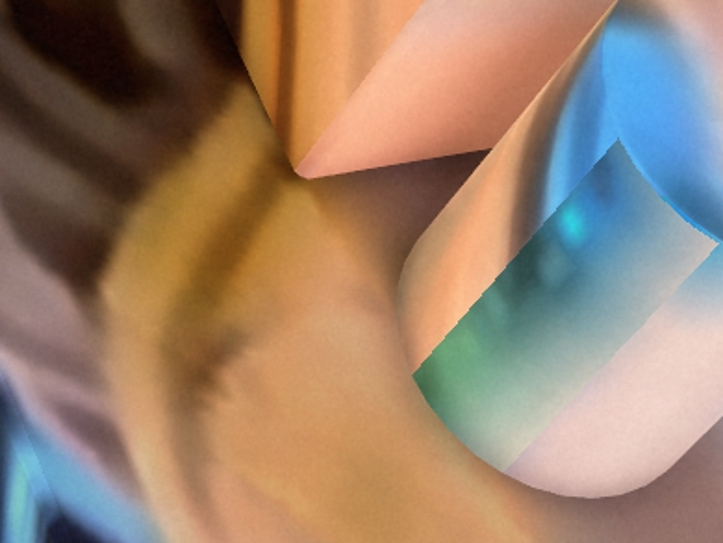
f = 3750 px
| the short cylinder near column 590, row 299 camera distance | 64.2 centimeters |
| 3D distance between the spot at pixel column 716, row 95 and the spot at pixel column 621, row 284 | 3.6 centimeters |
| the spot at pixel column 621, row 284 depth | 63.6 centimeters |
| the spot at pixel column 275, row 71 depth (from camera) | 69.5 centimeters |
| range the short cylinder near column 590, row 299 to the spot at pixel column 275, row 71 | 8.7 centimeters |
| the spot at pixel column 716, row 95 depth | 63.6 centimeters |
